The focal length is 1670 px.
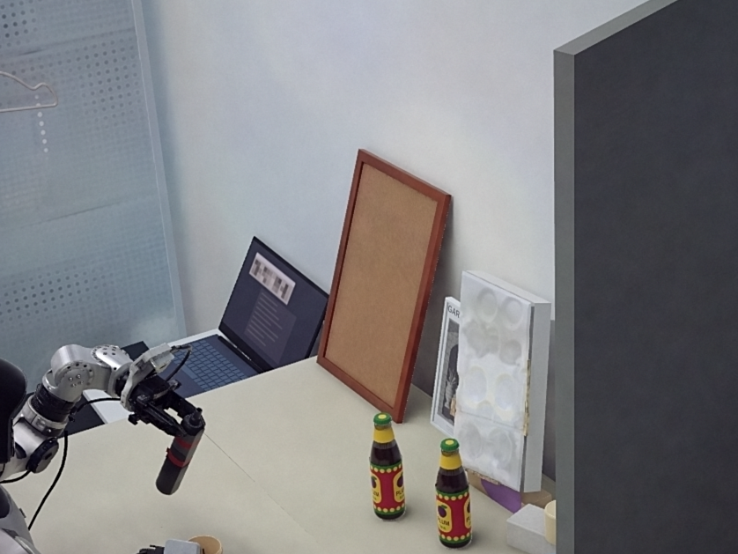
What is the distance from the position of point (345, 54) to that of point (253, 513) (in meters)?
0.86

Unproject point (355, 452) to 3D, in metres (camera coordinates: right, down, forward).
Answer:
(-0.023, 0.300, 2.850)

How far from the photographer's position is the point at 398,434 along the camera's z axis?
2.89 meters

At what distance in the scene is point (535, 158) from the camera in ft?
8.39

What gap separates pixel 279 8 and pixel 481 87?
0.70 meters

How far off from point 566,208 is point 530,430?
1.13 m

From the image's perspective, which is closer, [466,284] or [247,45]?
[466,284]

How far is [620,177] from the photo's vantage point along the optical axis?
153.4 centimetres

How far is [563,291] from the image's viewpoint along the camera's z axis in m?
1.52

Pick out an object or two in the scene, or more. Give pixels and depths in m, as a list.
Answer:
- plum tea bottle [449,483]: 2.514 m
- brown framed cork board [364,350]: 3.021 m

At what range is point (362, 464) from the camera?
2812mm

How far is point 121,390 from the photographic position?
2.43 meters

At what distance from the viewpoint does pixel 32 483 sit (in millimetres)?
2837

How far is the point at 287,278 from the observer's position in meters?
3.46

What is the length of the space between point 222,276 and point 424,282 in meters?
1.10

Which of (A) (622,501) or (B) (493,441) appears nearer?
(A) (622,501)

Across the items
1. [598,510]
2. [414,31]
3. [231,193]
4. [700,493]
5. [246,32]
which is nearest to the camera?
[598,510]

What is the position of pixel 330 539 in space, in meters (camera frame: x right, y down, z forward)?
(-0.060, 0.412, 2.614)
